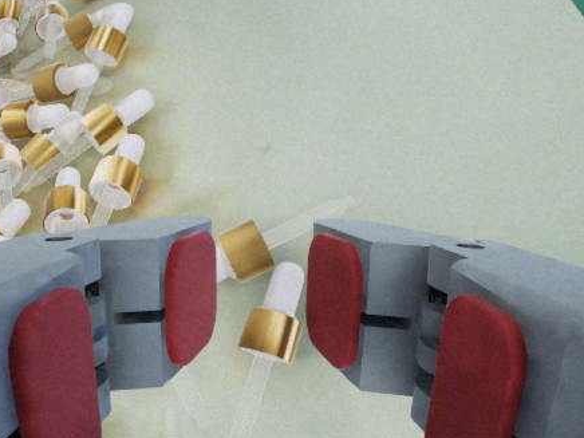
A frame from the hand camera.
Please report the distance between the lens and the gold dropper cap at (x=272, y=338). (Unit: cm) ~15.6cm
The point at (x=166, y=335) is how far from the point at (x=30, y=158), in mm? ~139mm
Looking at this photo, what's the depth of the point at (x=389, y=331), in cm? ~10.3cm
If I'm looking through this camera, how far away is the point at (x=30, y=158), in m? ~0.197m
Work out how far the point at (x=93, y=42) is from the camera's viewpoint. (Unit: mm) ~224mm
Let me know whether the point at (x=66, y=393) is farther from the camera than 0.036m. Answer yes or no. Yes
